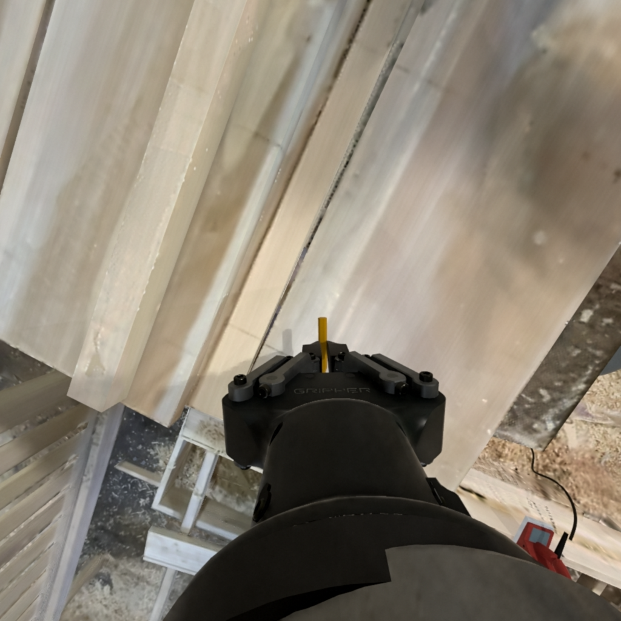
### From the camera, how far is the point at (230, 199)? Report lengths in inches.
9 in

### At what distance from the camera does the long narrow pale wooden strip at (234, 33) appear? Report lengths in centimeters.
20 cm

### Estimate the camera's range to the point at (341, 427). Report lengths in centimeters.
7 cm

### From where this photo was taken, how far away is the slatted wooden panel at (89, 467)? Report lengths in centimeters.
95 cm

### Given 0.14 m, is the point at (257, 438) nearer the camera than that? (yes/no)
yes

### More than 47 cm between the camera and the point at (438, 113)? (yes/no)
no

